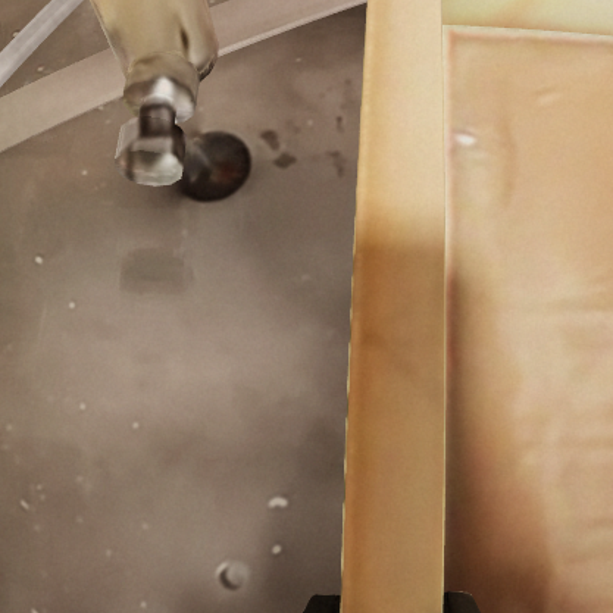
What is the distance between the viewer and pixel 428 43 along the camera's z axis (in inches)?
4.11

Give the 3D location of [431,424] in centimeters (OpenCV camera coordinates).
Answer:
(1.7, 1.6, 8.8)

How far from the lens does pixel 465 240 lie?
13.5 cm

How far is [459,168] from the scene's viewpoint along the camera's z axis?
0.458ft

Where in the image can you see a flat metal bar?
(36, 110)

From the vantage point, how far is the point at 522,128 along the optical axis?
14.1 cm

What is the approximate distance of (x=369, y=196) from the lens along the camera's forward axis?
0.098 meters

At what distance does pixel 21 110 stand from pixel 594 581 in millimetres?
229

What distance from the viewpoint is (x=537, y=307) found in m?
0.130

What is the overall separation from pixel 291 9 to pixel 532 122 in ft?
0.411

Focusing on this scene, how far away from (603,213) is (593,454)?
52 mm

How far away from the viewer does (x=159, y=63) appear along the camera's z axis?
0.421ft

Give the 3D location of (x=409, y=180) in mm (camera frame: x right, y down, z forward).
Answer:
(15, -19, 98)

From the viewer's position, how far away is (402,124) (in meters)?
0.101
